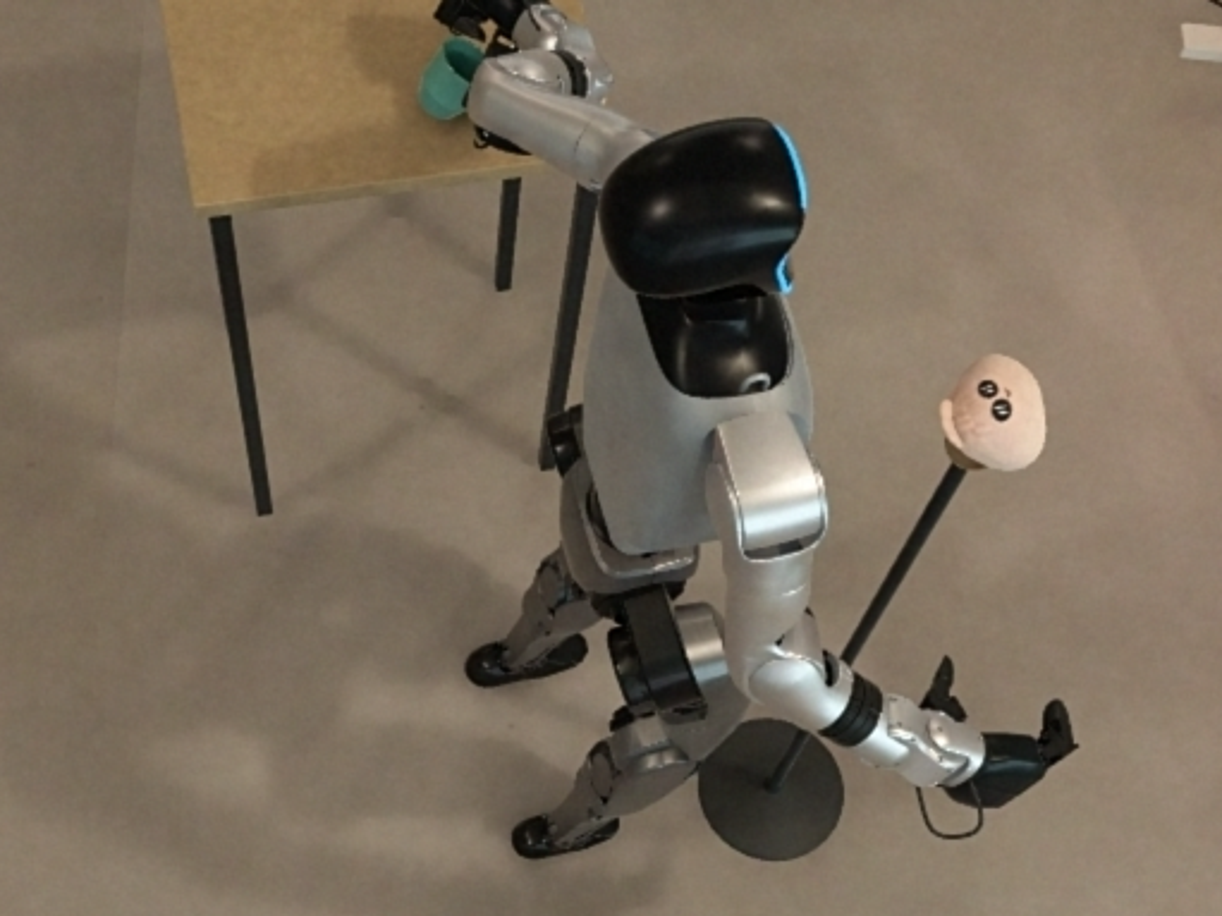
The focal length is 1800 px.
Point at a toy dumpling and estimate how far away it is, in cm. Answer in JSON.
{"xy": [1012, 429], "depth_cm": 142.7}
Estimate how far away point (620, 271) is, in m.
1.211
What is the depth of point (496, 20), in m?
1.702
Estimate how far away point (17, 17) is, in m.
2.761
